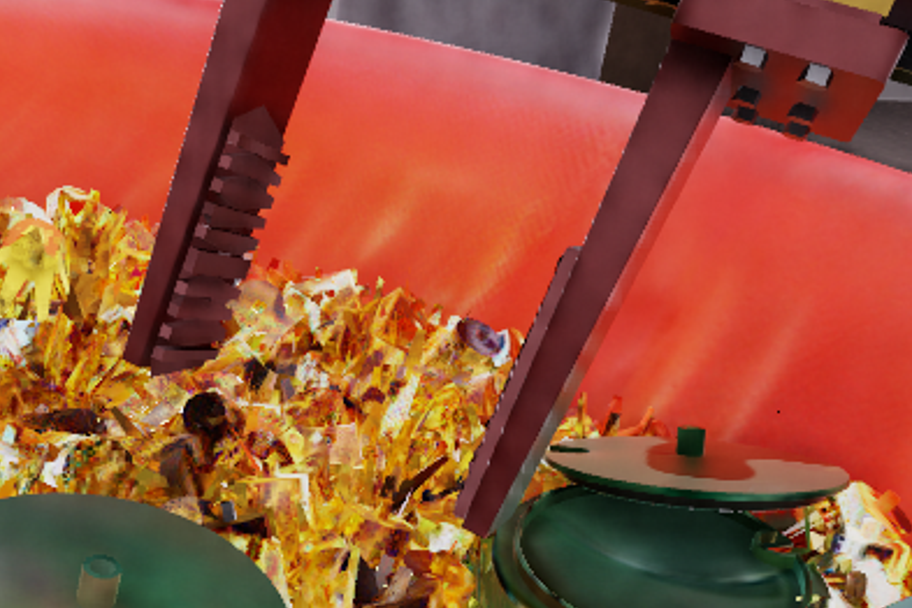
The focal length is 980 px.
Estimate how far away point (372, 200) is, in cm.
35.7
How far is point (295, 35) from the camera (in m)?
0.17
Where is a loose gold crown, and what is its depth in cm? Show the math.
Position in the image: (29, 244)
Edge pixels: (0, 314), (60, 231)
Size in the image = √((60 − 0)² + (314 − 231)²) = 102 px
Real size ≈ 3.1 cm
Distance = focal length × real size ÷ size in the image = 980 × 3.1 ÷ 102 = 29.8 cm
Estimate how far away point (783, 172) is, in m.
0.29
